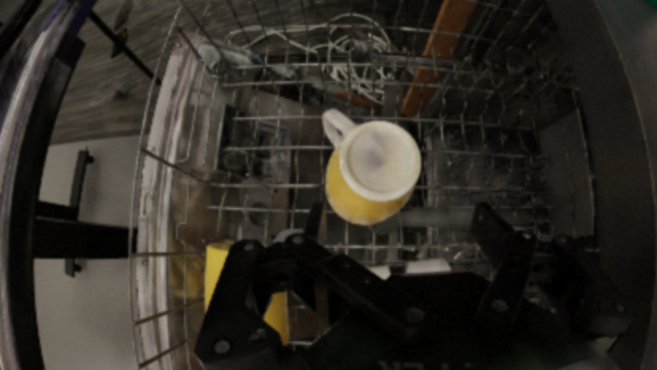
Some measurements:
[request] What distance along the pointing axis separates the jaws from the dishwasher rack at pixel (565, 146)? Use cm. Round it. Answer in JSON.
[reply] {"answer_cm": 15}
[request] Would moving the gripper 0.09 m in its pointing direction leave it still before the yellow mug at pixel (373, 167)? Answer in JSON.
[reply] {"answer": false}
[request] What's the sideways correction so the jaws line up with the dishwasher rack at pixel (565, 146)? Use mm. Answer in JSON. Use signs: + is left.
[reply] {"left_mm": -257}
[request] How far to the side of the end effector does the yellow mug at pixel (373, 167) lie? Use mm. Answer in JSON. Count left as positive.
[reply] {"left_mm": 11}
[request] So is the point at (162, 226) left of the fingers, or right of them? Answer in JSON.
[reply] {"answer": "left"}
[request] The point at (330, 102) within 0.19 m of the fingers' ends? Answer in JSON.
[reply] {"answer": false}
